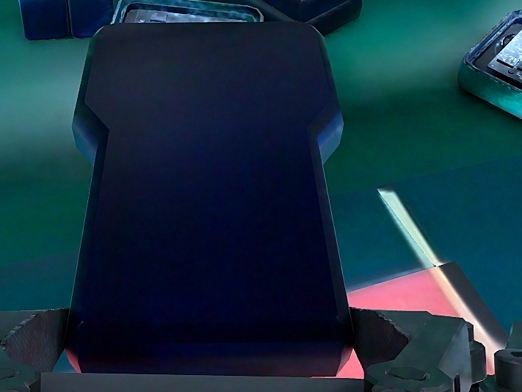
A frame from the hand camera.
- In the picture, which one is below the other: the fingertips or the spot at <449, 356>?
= the spot at <449, 356>
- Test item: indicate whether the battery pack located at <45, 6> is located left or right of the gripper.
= left
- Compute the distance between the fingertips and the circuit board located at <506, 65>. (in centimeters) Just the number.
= 32.6
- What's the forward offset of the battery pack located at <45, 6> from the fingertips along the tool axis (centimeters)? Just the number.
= 21.8
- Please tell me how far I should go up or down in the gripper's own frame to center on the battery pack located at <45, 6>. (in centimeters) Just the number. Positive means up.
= 15.6
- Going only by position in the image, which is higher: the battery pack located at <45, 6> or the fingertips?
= the battery pack located at <45, 6>
